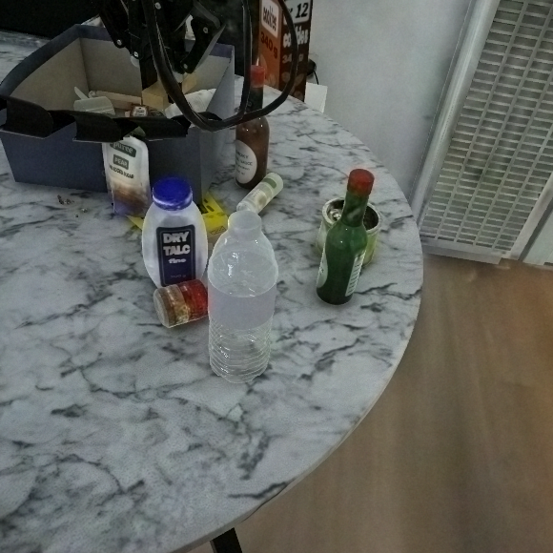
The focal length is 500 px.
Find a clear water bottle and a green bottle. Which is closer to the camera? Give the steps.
Clear water bottle: pixel (243, 274), depth: about 42.1 cm
Green bottle: pixel (347, 239), depth: about 55.7 cm
Compare the depths: 42.1 < 55.7
Answer: clear water bottle
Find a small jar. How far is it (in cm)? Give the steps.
Pixel: (182, 309)
Opposite edges: (172, 285), (183, 323)
Span in the image = sqrt((183 - 172)^2 + (323 - 285)^2) = 40 px
True span: about 4.4 cm
Depth = focal length * true span / span in the image = 500 * 4.4 / 40 = 55.0 cm
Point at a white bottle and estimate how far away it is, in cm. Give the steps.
Pixel: (187, 255)
Opposite edges: (142, 245), (207, 244)
Span in the image = sqrt((207 - 142)^2 + (245 - 244)^2) = 65 px
True span: about 7.2 cm
Depth = focal length * true span / span in the image = 500 * 7.2 / 65 = 55.4 cm
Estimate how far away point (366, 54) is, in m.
1.488
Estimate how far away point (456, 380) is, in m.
1.520
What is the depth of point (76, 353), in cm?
53.6
